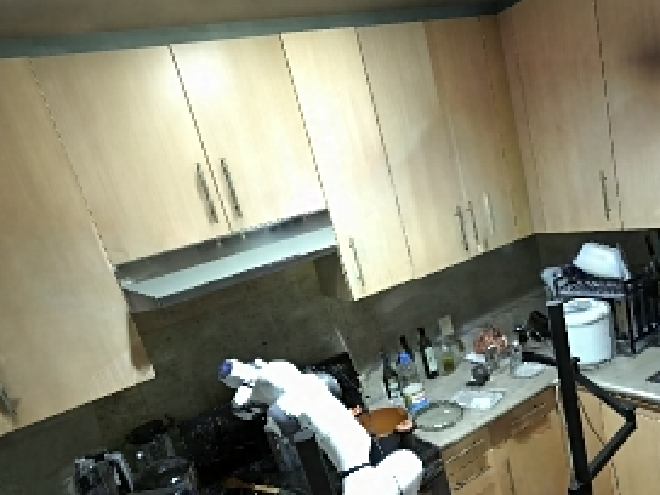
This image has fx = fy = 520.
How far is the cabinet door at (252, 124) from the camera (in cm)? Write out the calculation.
Real size ~ 38.1 cm
Opposite edges: (199, 139), (300, 111)
Apparent size = sqrt((300 - 199)**2 + (139 - 111)**2) = 105 px
Distance from the camera = focal length * real size / apparent size = 520 * 38.1 / 105 = 188.7 cm
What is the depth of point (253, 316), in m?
2.164
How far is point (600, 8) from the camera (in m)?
1.905
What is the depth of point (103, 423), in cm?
191.1
